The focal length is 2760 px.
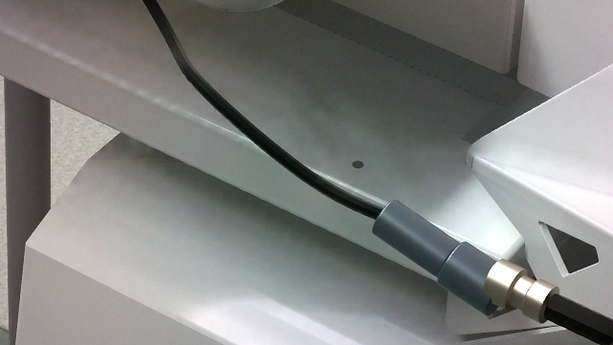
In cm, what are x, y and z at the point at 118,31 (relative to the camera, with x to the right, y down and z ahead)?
(-9.9, -7.4, 144.8)

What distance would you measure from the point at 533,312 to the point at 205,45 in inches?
13.73

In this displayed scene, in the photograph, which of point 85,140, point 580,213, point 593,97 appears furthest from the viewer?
point 85,140

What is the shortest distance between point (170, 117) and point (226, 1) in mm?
165

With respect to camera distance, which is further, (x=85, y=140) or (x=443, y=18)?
(x=85, y=140)

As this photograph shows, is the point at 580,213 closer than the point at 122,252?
Yes

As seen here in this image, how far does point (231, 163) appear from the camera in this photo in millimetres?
1397

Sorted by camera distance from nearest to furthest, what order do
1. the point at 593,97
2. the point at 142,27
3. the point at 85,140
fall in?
the point at 593,97
the point at 142,27
the point at 85,140

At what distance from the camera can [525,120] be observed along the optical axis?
136.9 cm

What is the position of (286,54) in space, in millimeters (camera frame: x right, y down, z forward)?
(-10, -61, 1437)

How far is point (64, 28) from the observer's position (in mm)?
1448

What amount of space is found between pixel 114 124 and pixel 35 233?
117mm

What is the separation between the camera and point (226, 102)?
3.981ft

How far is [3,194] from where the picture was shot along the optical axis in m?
2.383

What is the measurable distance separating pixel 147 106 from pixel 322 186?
0.761 feet

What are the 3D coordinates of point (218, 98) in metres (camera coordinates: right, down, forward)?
(-0.039, -0.032, 1.214)

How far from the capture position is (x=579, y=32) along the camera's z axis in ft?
4.531

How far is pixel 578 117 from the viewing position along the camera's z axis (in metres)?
1.363

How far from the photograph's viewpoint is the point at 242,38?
1.446m

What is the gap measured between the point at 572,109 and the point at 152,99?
21.4cm

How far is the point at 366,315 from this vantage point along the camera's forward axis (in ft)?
4.791

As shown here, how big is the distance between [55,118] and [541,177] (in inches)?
46.16
